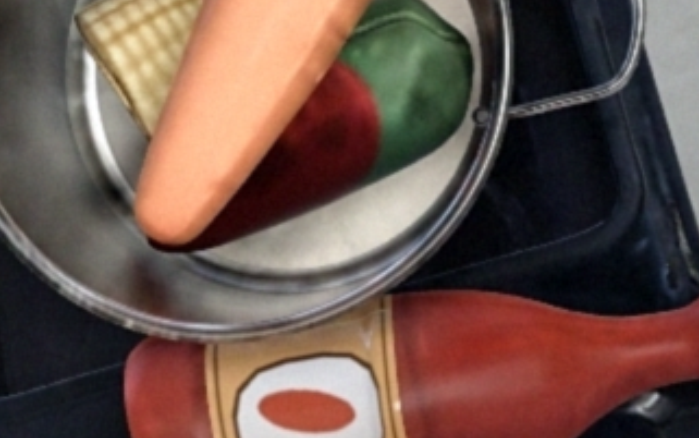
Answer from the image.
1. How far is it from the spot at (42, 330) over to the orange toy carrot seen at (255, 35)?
About 10 cm
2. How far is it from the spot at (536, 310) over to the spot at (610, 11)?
About 7 cm
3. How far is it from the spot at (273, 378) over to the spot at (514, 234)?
About 8 cm
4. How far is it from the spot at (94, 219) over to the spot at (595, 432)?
About 10 cm
